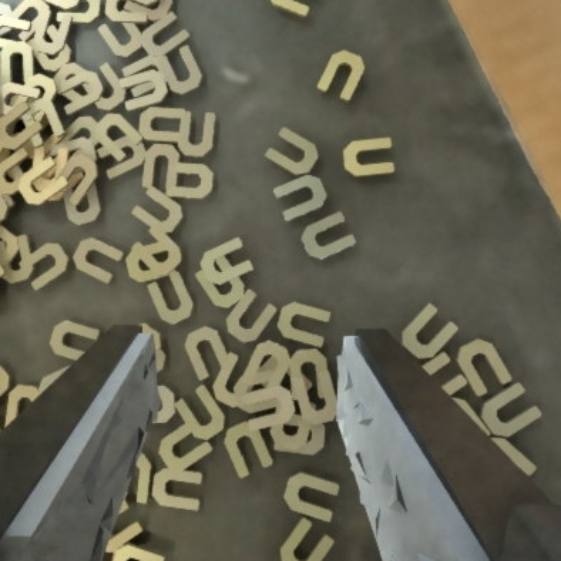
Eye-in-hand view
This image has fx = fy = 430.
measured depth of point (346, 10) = 114 mm
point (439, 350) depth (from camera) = 108 mm
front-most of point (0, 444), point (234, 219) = point (0, 444)
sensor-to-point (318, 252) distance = 107 mm
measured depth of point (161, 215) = 109 mm
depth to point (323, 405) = 106 mm
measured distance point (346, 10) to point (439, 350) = 89 mm
